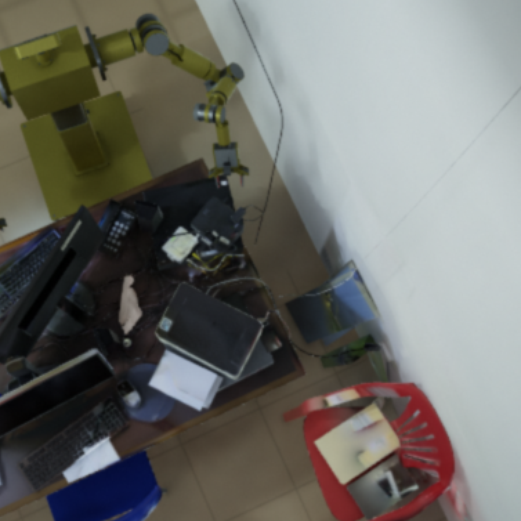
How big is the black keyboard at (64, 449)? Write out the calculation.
True size: about 44.2 cm
Opposite edges: (24, 479), (119, 409)
Size in pixels = sqrt((119 - 24)^2 + (479 - 409)^2) = 118 px
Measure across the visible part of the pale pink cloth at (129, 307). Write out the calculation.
True size: about 21.9 cm
Opposite edges: (129, 276), (129, 331)
Size in pixels = 331 - 276 = 55 px
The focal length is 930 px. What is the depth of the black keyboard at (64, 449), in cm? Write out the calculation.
Distance from the camera = focal length * true size / size in pixels = 930 * 44.2 / 118 = 348.4 cm
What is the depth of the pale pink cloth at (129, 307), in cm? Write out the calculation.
Distance from the camera = focal length * true size / size in pixels = 930 * 21.9 / 55 = 370.3 cm
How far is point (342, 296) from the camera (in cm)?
399.4
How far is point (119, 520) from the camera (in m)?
3.76
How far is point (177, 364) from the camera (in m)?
3.55
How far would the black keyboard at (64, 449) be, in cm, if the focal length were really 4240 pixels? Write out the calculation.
Distance from the camera = focal length * true size / size in pixels = 4240 * 44.2 / 118 = 1588.2 cm
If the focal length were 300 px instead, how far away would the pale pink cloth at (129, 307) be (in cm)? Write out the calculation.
Distance from the camera = focal length * true size / size in pixels = 300 * 21.9 / 55 = 119.5 cm
